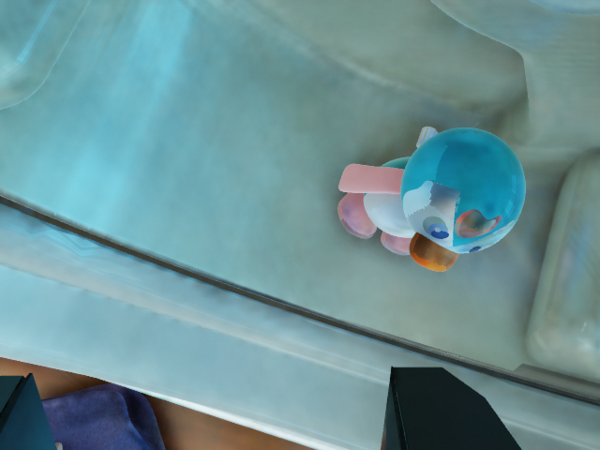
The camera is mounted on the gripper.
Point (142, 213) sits 20 cm from the camera.
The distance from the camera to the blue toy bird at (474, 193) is 16 cm.
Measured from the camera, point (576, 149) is 21 cm away.
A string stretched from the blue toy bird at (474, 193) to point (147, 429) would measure 21 cm.
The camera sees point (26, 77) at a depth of 12 cm.
